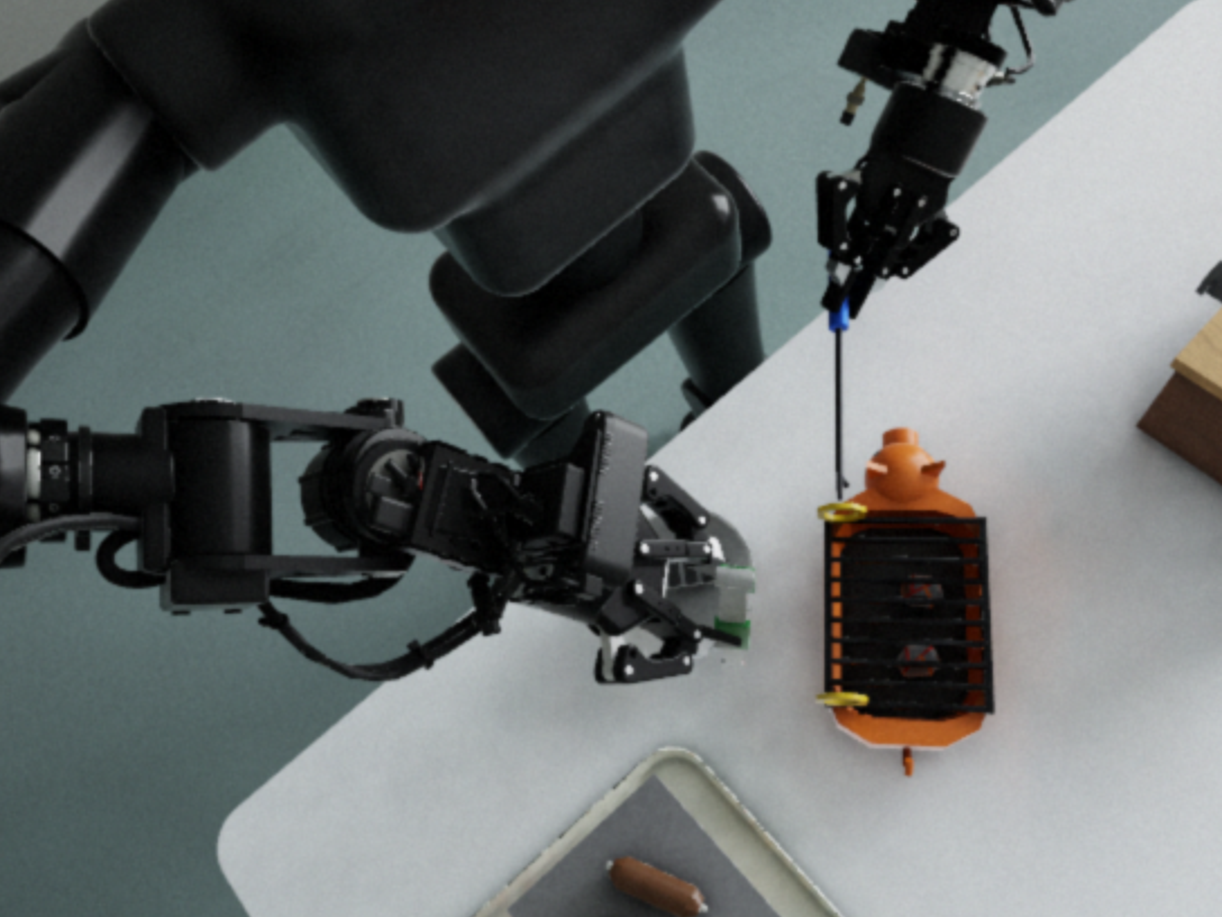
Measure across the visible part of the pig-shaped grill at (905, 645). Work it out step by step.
Physical size ~ 27.4 cm
Edge pixels: (905, 427), (905, 774)
Size in pixels = 774 - 427 = 347 px
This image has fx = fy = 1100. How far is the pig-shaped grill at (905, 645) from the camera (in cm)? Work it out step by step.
Distance = focal length * physical size / size in pixels = 1100 * 27.4 / 347 = 86.9 cm
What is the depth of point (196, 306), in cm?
207.5
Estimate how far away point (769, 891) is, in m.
0.855
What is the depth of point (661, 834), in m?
0.761
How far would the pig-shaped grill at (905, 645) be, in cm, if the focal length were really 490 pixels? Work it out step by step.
Distance = focal length * physical size / size in pixels = 490 * 27.4 / 347 = 38.7 cm
